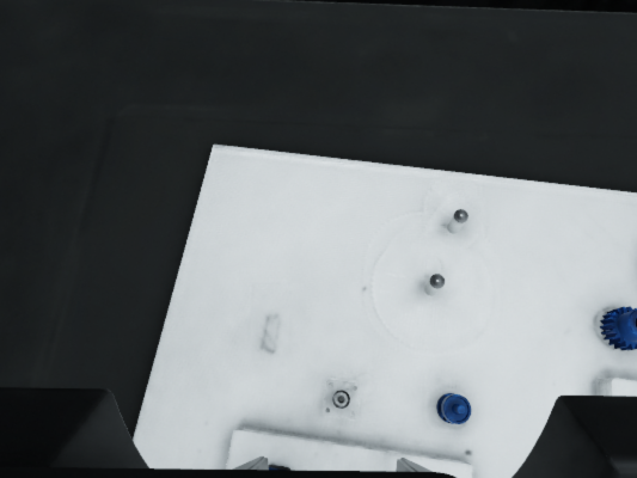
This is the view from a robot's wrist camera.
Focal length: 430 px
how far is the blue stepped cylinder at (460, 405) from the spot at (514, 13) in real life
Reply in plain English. Straight-line distance, the spot at (514, 13) to the blue stepped cylinder at (460, 405): 11.0in.
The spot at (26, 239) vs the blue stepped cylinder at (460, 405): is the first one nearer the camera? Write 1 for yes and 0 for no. 0
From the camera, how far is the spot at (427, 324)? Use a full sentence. The spot at (427, 324) lies at roughly 9.1in from the camera.
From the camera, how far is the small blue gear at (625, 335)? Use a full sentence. Seen from the camera, the small blue gear at (625, 335) lies at a depth of 8.3in.
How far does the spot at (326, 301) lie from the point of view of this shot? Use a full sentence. The camera sees the spot at (326, 301) at a depth of 9.4in.
